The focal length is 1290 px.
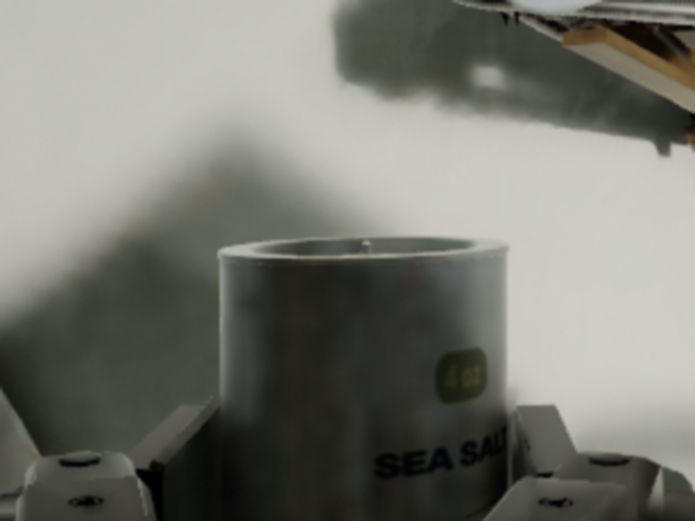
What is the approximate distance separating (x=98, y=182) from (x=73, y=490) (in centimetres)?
21.9

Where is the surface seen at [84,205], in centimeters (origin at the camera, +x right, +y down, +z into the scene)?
(-6.6, -1.4, 32.8)

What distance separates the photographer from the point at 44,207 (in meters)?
0.330

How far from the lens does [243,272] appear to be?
16.8cm

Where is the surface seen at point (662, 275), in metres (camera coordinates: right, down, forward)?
(0.072, 0.003, 0.292)

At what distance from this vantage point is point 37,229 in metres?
0.327

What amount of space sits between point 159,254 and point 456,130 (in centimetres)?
7.9

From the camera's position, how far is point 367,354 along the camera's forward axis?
16.1cm

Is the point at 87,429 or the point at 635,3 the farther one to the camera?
the point at 87,429

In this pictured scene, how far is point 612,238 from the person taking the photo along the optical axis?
298 millimetres

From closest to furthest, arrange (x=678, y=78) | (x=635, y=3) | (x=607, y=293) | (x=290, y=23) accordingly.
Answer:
(x=635, y=3) < (x=678, y=78) < (x=607, y=293) < (x=290, y=23)

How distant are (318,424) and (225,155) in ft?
0.573

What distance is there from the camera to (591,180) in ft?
1.006

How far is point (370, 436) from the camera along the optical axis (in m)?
0.162

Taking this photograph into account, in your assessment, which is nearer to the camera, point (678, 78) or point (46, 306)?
point (678, 78)

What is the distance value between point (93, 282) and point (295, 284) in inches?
6.43

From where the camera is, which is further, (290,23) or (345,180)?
(290,23)

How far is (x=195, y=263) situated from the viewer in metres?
0.314

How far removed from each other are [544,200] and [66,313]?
0.117 metres

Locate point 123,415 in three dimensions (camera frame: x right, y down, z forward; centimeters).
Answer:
(-5.0, 3.5, 29.7)

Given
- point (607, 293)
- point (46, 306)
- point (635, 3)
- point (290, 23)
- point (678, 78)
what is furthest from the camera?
point (290, 23)

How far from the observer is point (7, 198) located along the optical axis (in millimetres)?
333

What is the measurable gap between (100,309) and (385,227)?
70 millimetres
